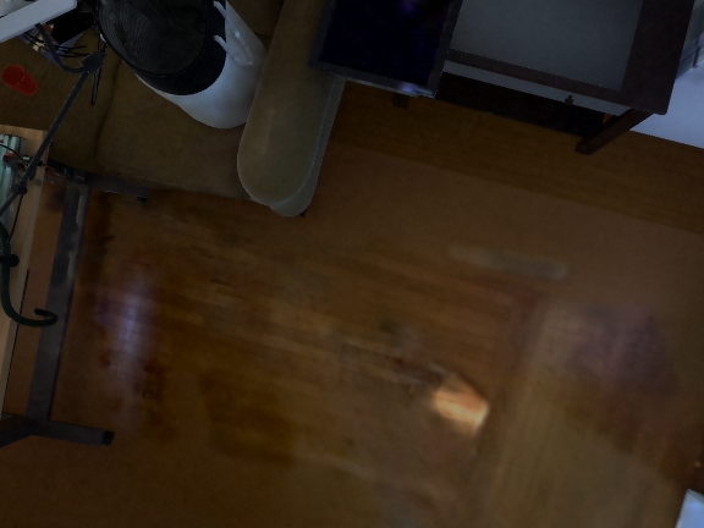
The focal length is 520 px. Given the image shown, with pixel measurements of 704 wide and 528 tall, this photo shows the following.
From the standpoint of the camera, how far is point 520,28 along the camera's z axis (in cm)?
162.3

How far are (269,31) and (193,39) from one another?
0.849 ft

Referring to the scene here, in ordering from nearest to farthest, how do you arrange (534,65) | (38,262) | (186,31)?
1. (534,65)
2. (186,31)
3. (38,262)

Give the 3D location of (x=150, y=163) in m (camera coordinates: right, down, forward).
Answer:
(-0.684, -0.345, 1.825)

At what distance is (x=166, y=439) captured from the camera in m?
2.283

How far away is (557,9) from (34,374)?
95.36 inches

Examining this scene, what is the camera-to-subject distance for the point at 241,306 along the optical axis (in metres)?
2.279

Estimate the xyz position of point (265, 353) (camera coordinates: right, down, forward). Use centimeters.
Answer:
(-36.8, 38.8, 226.3)

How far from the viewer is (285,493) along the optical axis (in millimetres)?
2234

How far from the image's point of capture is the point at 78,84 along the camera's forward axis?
1198 mm

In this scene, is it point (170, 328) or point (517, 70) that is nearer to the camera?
point (517, 70)

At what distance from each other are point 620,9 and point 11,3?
1.782 meters

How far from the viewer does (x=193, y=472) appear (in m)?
2.268

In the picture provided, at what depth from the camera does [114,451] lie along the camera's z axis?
2299 millimetres

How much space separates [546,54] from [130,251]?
72.64 inches

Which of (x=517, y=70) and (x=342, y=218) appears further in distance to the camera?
(x=342, y=218)

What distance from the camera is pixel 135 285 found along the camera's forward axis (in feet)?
7.610
